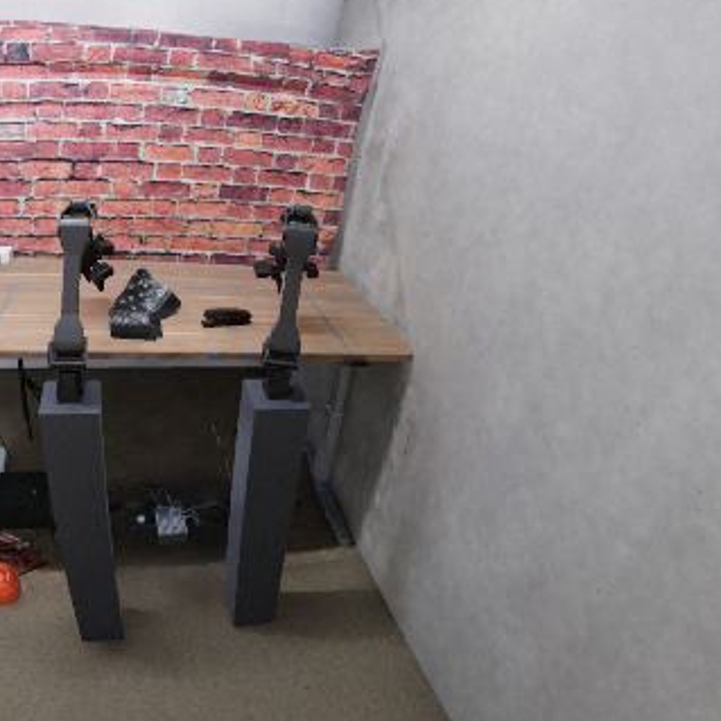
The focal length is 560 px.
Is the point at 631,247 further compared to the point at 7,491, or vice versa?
the point at 7,491

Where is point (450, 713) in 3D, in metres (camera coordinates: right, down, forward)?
(0.272, 1.094, 1.495)

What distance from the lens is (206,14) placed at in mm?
2223

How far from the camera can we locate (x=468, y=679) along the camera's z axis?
142.6cm

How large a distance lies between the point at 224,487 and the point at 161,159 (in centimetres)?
133.5

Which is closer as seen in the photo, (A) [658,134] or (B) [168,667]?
(A) [658,134]

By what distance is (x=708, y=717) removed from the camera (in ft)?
2.422

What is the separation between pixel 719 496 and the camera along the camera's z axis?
79.9cm

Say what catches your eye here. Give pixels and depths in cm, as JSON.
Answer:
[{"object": "black bandana", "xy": [132, 306], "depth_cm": 161.0}]

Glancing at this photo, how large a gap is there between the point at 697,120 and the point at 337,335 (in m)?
1.206

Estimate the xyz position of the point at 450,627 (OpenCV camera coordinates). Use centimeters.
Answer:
(26.4, 79.1, 152.7)

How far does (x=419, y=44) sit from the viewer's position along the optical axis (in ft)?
5.727

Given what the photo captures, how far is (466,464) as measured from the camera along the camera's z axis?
1494 millimetres

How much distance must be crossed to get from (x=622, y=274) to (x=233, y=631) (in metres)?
1.545

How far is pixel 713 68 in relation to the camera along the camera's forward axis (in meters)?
0.777

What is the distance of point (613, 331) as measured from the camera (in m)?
1.040

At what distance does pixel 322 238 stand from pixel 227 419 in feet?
3.465
